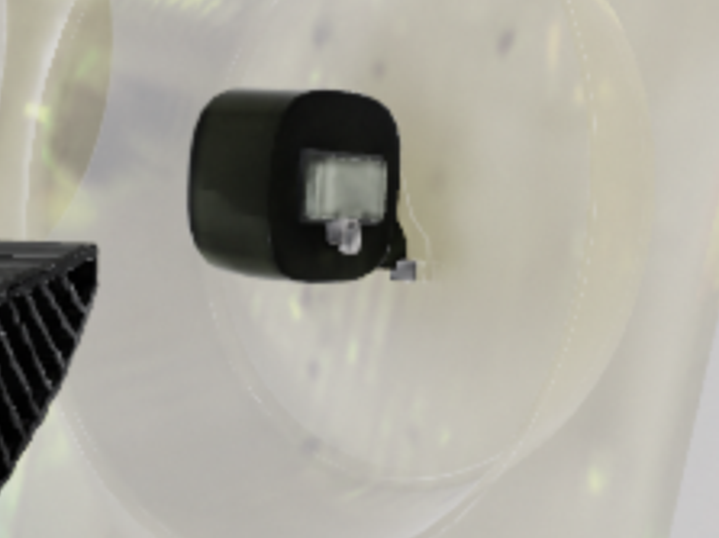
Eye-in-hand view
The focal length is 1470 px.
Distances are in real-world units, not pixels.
Pixel (275, 246) and pixel (265, 217) are 0.4 centimetres apart.
Taking depth into account, pixel (349, 259) and pixel (207, 198) are 2.3 centimetres apart.
Between pixel (333, 156) and pixel (372, 259), the distance is 1.9 centimetres.
The estimated depth of pixel (265, 217) from the camera is 21.2 centimetres.
The depth of pixel (207, 198) is 22.0 centimetres.
The camera is separated from pixel (275, 246) by 21.3 centimetres.
